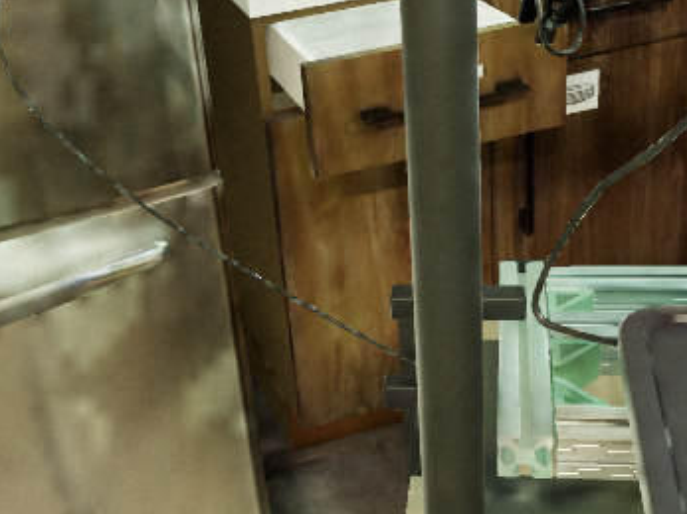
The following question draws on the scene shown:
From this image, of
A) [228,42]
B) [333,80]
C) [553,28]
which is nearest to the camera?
[553,28]

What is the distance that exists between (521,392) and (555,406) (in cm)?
3.6

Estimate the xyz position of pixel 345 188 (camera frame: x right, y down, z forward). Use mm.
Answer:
(3, -105, 1677)

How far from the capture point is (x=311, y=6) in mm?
1551

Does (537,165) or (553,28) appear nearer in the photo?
(553,28)

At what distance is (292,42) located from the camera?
1478 mm

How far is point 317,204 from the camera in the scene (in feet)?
5.49

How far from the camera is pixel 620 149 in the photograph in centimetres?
181.8

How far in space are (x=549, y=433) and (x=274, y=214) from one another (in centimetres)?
96.8

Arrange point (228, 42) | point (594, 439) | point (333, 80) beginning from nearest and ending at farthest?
1. point (594, 439)
2. point (333, 80)
3. point (228, 42)

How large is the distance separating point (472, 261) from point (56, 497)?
103.0 centimetres

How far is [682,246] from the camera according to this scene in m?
1.96

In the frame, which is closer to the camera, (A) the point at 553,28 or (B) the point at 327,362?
(A) the point at 553,28

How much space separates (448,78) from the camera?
483 millimetres

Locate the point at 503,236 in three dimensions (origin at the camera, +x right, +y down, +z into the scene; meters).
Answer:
(0.262, -0.034, 1.818)

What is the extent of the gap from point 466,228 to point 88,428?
97.3 centimetres

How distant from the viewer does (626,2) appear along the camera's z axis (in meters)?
1.66

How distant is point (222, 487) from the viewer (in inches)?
59.74

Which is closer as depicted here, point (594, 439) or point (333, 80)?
point (594, 439)

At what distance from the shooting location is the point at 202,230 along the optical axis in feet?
4.38

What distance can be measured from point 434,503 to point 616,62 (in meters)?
1.27

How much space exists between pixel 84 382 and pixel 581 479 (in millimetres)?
755

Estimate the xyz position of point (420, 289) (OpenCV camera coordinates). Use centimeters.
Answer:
(3.8, 1.6, 54.4)
